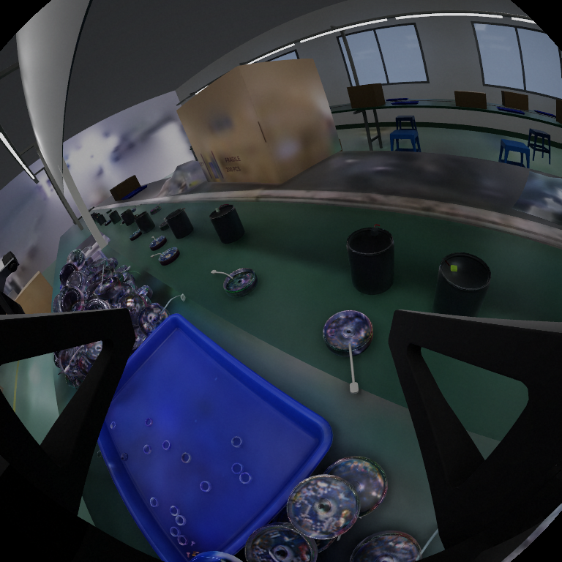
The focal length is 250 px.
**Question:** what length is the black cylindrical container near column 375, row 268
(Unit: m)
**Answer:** about 0.097 m

